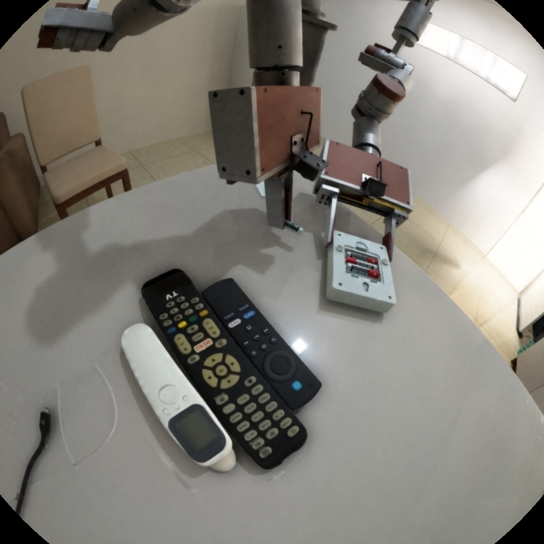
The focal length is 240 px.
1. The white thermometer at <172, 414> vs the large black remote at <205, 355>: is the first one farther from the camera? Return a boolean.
False
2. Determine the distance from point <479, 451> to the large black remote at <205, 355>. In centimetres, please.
35.0
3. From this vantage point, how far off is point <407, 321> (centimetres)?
27.2
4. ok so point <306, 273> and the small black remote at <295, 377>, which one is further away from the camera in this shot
point <306, 273>
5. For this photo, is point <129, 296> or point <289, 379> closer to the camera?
point <289, 379>
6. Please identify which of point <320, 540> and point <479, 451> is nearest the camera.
point <320, 540>
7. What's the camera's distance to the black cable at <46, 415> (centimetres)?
12.1
